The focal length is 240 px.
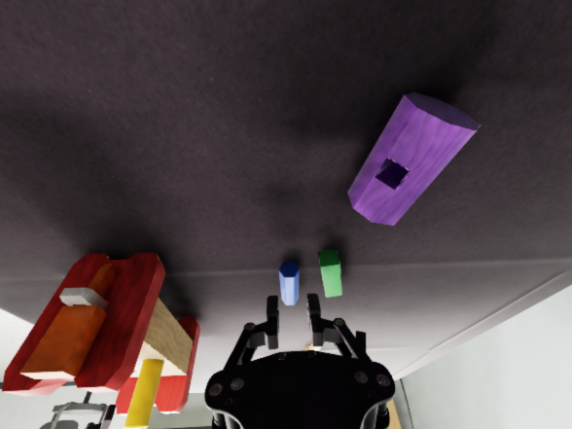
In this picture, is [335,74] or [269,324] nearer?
[335,74]

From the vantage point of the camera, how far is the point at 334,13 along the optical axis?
0.09 m

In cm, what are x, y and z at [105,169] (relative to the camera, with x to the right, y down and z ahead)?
(-9.6, -2.4, 12.8)

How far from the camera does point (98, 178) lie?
132mm

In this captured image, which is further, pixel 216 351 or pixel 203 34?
pixel 216 351

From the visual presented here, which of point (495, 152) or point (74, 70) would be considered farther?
point (495, 152)

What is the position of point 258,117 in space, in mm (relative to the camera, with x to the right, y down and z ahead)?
(-13, -45, 112)

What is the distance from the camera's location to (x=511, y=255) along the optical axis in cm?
21.1

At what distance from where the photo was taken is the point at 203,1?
0.270 feet

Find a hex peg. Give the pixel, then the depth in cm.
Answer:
[285, 274], 19.0 cm

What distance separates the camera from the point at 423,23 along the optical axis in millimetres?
90

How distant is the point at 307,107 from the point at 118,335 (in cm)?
16.4

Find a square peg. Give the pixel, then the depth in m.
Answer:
[330, 287], 0.205 m

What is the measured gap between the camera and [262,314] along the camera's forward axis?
0.28 m

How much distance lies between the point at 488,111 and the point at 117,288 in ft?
0.77

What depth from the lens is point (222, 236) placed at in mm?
173

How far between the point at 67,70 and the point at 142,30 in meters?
0.04

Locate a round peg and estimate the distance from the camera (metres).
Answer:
(147, 389), 0.174 metres

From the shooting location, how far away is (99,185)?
135 mm

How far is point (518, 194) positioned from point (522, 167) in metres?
0.02
